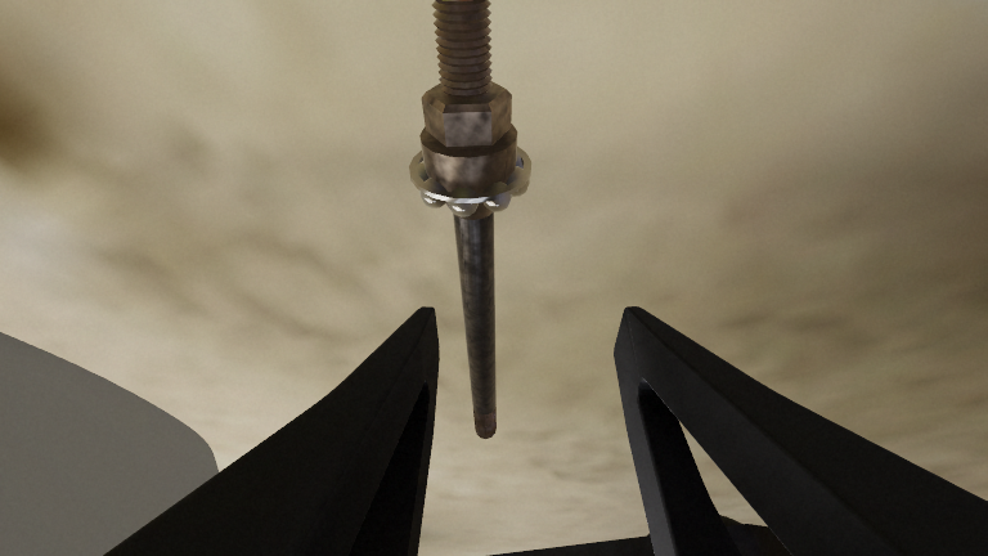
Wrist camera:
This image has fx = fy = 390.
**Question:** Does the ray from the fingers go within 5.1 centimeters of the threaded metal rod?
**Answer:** Yes

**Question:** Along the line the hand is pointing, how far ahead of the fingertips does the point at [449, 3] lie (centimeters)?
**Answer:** About 0.9 centimeters, forward only.

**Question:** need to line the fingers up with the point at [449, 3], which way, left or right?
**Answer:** That's left.

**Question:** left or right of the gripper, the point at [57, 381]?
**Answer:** Should be left.

